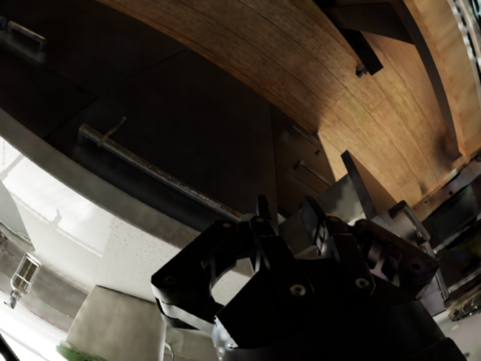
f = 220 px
Measure the sideways offset of the surface at column 294, row 230 from the jaws. Roughly is fine.

Right 3 in

Give me the fingertip distance to the surface at column 29, row 215. Roughly is fine.

~17 in

If the gripper moves 10 in in the direction it points, is it still short of the surface at column 294, row 230, or not? (yes/no)

No

My fingers vs the surface at column 406, row 19: how far apart, left to right? Roughly is fine.

Right 10 in

What's the approach distance from the fingertips to the surface at column 406, row 19? Roughly is fine.

~6 in

